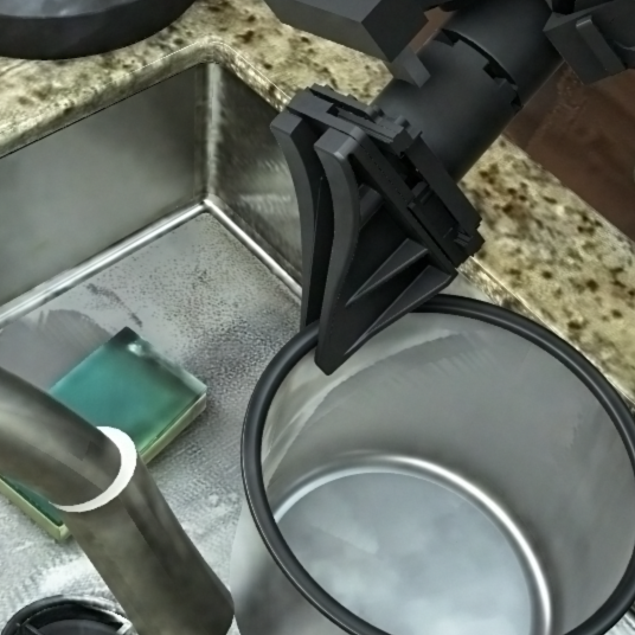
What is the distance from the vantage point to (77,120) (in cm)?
88.1

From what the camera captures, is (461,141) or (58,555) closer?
(461,141)

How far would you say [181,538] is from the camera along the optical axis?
0.382m

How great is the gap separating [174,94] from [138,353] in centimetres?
17.2

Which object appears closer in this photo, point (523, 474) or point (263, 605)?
point (263, 605)

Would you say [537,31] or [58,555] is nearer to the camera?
[537,31]

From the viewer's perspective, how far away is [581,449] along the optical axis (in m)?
0.723

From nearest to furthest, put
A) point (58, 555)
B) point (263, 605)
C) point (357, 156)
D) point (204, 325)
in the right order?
1. point (357, 156)
2. point (263, 605)
3. point (58, 555)
4. point (204, 325)

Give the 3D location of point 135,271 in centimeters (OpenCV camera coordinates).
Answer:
(-12.6, -3.2, 98.3)

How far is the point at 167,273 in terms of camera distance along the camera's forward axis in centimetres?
98.5

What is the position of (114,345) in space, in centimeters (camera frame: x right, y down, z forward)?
(-13.0, 1.8, 91.0)

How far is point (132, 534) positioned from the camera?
0.359m

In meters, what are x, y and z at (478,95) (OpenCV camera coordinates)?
(0.075, -0.103, 0.658)

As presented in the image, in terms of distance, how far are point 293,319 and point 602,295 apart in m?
0.242

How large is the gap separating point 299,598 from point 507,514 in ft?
0.677

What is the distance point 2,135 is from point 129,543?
20.93 inches

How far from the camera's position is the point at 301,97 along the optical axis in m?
0.667

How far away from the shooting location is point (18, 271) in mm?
937

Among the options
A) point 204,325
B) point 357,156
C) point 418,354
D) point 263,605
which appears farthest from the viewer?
point 204,325

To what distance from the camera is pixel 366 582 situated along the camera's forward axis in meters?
0.762

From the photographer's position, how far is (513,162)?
0.863 meters

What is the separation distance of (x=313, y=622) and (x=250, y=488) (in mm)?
66

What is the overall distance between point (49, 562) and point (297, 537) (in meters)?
0.171
